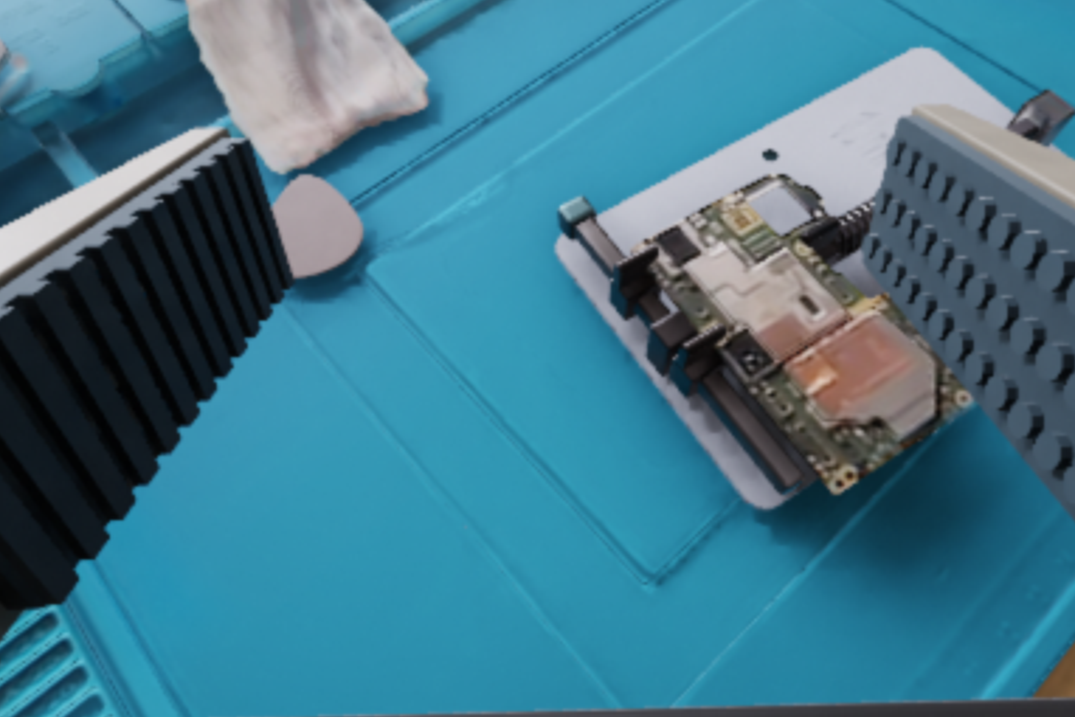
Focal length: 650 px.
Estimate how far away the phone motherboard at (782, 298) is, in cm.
13.2
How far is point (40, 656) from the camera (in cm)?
12.4
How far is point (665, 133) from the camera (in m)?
0.175
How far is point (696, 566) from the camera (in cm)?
13.1
